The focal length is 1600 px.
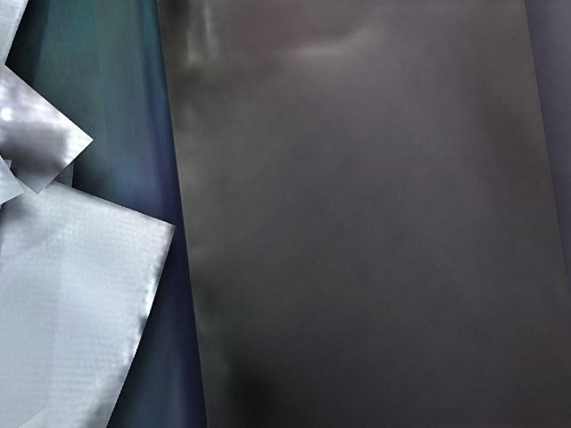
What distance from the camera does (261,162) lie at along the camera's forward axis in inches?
52.45

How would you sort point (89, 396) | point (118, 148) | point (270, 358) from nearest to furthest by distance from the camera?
point (89, 396)
point (118, 148)
point (270, 358)

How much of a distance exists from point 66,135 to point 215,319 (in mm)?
789

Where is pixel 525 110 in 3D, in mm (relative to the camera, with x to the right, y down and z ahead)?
(206, -89, 1372)

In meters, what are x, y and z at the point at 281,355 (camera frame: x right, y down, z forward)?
(-0.003, 0.112, 1.270)

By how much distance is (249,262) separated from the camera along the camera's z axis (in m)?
1.297

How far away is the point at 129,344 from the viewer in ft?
1.533

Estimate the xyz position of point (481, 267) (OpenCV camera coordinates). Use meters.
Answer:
(0.161, 0.044, 1.312)

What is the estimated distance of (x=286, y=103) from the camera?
4.446 feet

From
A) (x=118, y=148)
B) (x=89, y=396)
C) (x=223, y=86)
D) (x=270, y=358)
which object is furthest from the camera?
(x=223, y=86)

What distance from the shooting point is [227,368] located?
126.2 cm

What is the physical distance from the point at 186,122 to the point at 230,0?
4.89 inches

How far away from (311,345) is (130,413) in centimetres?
80.0

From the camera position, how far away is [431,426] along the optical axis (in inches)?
49.51

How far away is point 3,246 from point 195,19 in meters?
0.920

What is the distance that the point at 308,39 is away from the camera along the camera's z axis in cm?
138.0

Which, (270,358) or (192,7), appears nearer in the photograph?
(270,358)

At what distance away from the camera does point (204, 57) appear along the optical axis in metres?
1.366

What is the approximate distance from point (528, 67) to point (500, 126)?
0.064 meters

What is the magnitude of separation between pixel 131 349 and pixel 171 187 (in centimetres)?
6.5

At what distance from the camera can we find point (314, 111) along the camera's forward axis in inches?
53.33

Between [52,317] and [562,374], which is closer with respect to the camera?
[52,317]

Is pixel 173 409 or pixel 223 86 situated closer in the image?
pixel 173 409
